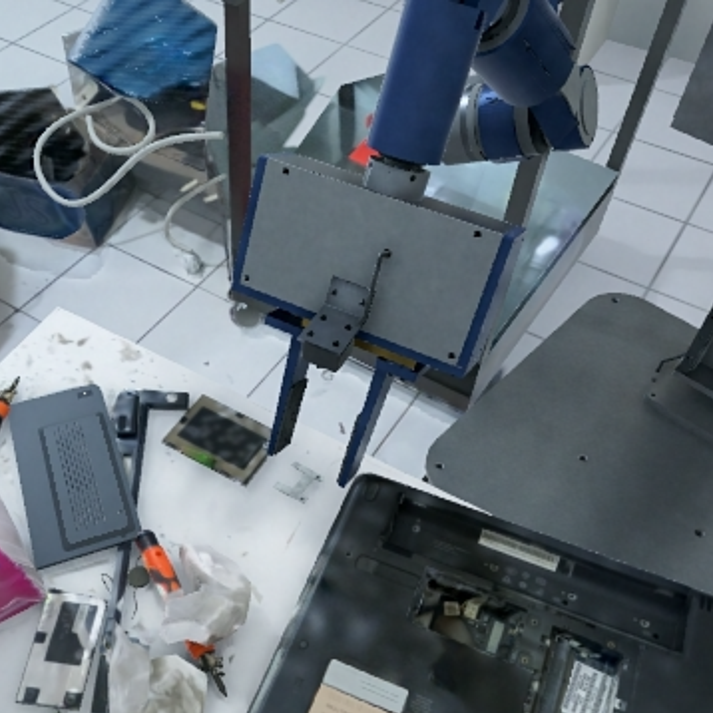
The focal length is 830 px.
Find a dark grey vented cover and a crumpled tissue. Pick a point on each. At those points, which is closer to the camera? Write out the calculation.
Dark grey vented cover: pixel (84, 504), depth ≈ 60.5 cm
Crumpled tissue: pixel (230, 592), depth ≈ 53.0 cm
Compare the depths: 53.0 < 60.5
Closer to the camera: crumpled tissue
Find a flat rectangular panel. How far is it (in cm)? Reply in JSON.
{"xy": [218, 423], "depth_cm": 66.2}
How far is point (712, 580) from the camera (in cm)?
106.7
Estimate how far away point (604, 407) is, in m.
1.25
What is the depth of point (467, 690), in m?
0.49
